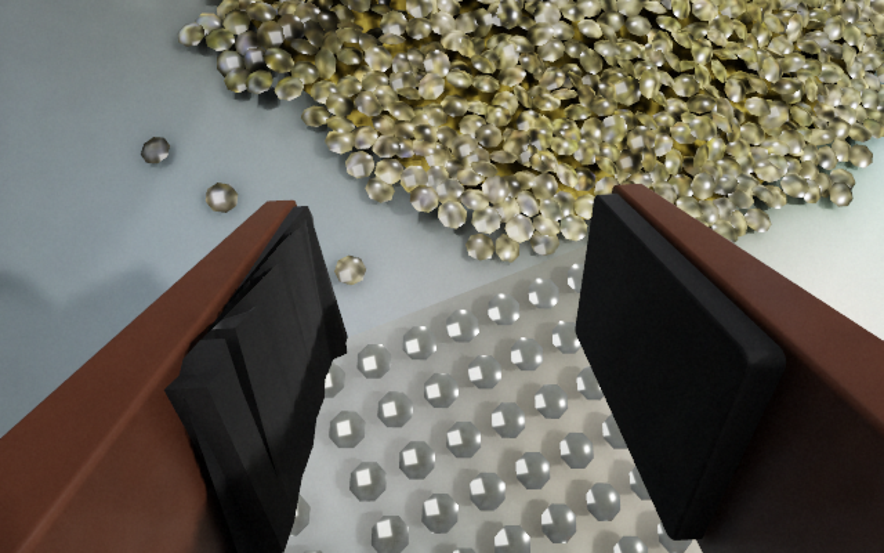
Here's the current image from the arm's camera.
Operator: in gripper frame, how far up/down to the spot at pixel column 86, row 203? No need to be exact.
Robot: In the gripper's frame, the vertical correction needed to align with the spot at pixel column 86, row 203 is 3 centimetres down.
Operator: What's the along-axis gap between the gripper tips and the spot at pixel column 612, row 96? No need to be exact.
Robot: 15 centimetres along the approach axis.
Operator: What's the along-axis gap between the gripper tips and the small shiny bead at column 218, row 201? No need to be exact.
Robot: 11 centimetres along the approach axis.
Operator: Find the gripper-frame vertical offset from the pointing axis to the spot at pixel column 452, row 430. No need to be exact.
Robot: The gripper's vertical error to the spot at pixel column 452, row 430, expressed in its own frame, is 10 centimetres down.
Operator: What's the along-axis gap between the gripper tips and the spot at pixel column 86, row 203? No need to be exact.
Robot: 11 centimetres along the approach axis.
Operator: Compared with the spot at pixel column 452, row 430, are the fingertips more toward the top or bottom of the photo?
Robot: The fingertips are closer to the top edge than the spot at pixel column 452, row 430.
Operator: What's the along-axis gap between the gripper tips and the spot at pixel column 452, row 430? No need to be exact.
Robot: 5 centimetres along the approach axis.
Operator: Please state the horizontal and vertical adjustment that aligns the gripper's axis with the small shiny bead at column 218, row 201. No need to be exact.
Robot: Move the gripper 9 centimetres to the left and 3 centimetres down.
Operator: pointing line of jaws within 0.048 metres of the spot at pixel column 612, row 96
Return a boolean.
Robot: False
